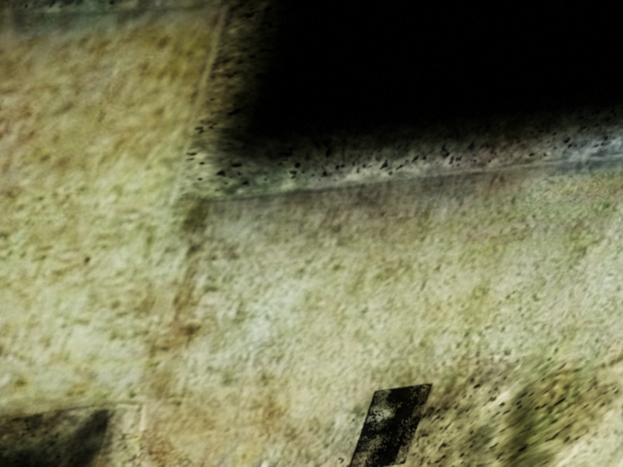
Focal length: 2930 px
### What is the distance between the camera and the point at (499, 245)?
2.94 m.

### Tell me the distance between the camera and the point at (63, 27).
2.49 m.

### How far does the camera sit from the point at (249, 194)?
2.73 m.

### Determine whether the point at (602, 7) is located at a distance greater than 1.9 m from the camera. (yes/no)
Yes.

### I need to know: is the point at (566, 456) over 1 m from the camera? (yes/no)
Yes.

